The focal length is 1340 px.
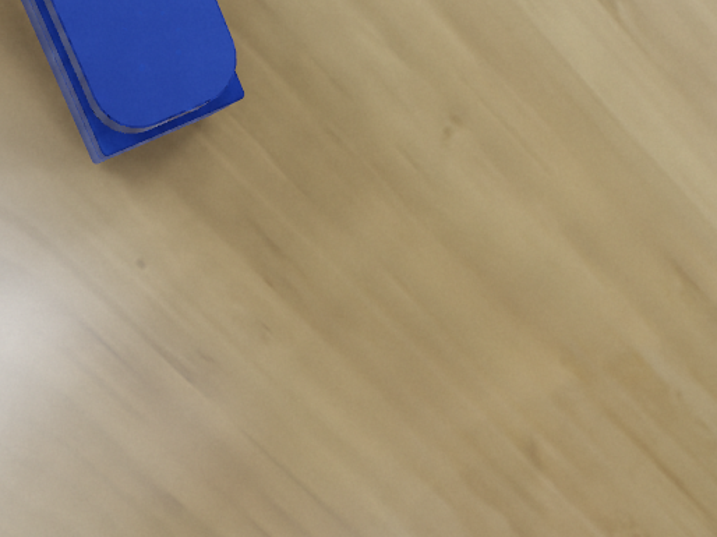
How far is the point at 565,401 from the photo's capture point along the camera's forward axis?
1.163ft

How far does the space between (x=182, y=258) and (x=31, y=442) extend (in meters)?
0.06

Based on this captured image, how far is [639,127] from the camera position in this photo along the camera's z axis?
355 mm

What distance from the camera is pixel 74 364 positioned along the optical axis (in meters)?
0.33

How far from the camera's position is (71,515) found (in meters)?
0.33

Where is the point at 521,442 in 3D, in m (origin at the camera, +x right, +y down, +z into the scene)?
(0.043, 0.046, 0.352)

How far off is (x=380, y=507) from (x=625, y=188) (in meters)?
0.10

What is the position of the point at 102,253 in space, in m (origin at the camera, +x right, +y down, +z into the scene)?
(-0.062, -0.004, 0.325)

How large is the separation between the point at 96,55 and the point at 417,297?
12.4 centimetres

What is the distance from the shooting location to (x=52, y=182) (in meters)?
0.32

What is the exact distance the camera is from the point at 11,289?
321mm

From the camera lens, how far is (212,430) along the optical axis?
0.33 m

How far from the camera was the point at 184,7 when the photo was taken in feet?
0.82

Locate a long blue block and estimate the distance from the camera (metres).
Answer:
(117, 34), 0.248 metres

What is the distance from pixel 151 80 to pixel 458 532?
0.516 ft
